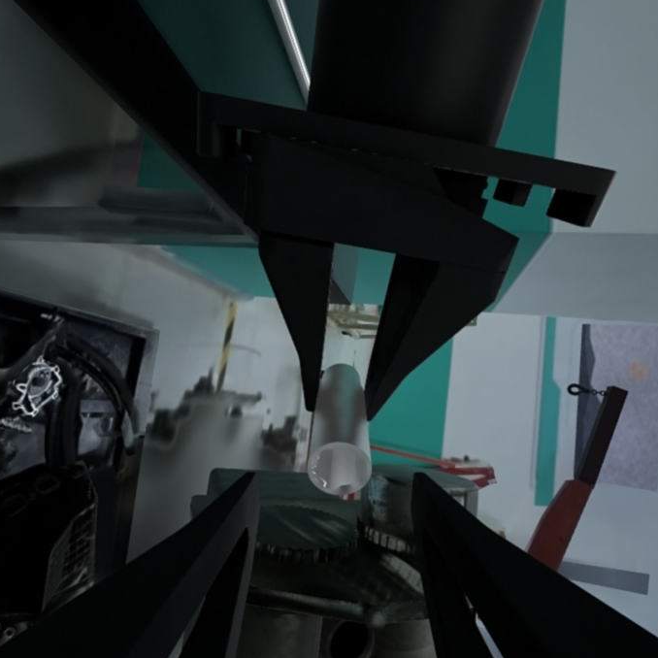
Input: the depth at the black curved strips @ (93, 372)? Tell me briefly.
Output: It's about 82.1 cm away.
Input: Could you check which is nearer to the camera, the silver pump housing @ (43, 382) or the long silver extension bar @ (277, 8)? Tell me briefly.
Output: Pretty sure it's the long silver extension bar.
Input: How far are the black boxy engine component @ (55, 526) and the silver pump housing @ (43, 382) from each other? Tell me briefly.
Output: About 27.1 cm apart.
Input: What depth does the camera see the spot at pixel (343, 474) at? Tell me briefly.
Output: 12.9 cm.
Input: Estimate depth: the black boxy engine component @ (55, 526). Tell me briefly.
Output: 71.3 cm or so.
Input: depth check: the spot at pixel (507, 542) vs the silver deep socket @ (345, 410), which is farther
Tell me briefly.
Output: The silver deep socket @ (345, 410) is deeper.
